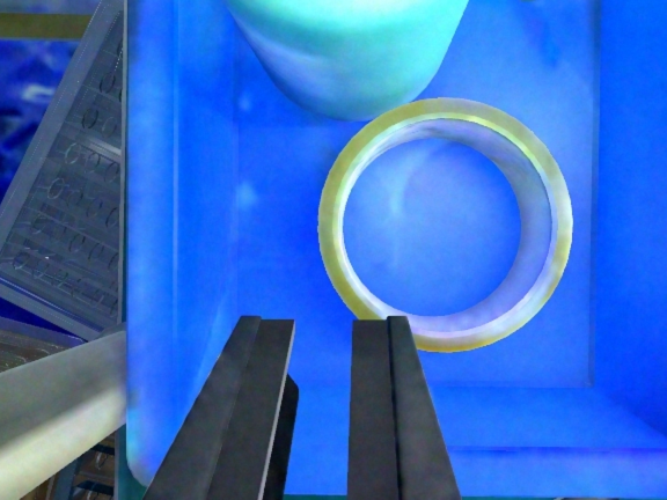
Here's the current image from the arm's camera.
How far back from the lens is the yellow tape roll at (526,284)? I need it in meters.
0.211 meters.
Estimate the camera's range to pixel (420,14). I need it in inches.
5.3 inches.
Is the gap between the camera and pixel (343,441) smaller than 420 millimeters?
Yes.
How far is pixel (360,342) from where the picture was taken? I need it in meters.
0.121 meters.
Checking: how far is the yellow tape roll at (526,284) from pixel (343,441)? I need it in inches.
3.4 inches.
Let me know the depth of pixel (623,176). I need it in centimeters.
21.5 centimeters.
